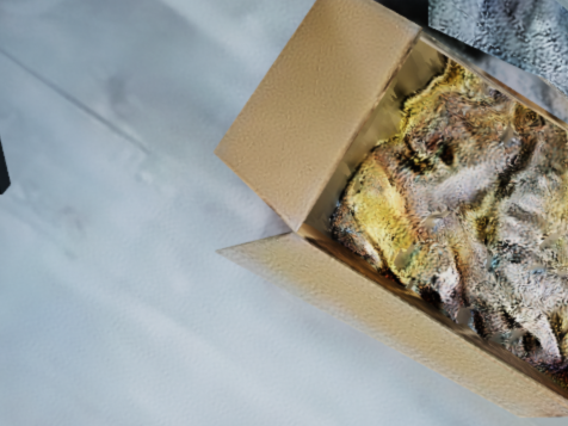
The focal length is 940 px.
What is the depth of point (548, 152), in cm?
106.1
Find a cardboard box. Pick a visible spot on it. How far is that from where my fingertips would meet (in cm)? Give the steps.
Where the fingertips would meet: pixel (387, 46), depth ≈ 10.3 cm
Cardboard box: pixel (516, 271), depth ≈ 108.5 cm
Ahead = object depth - fingertip depth = 108.5 - 10.3 = 98.2 cm
Right of the fingertips ≈ 12.7 cm
Down from the fingertips ≈ 8.8 cm
Total distance = sqrt(ahead^2 + right^2 + down^2) = sqrt(98.2^2 + 12.7^2 + 8.8^2) = 99.4 cm
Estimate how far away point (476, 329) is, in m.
1.13
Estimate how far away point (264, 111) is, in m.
1.02
